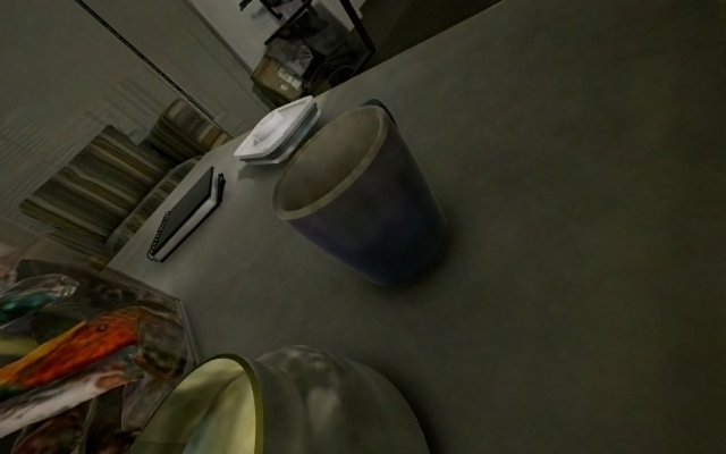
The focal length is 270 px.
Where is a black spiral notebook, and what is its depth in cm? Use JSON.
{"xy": [196, 204], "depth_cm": 41.7}
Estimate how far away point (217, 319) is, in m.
0.221
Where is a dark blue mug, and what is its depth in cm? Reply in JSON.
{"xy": [361, 219], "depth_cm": 9.4}
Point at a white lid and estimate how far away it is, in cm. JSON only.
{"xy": [293, 125], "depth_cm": 32.9}
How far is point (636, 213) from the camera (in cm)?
9.2
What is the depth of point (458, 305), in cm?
11.0
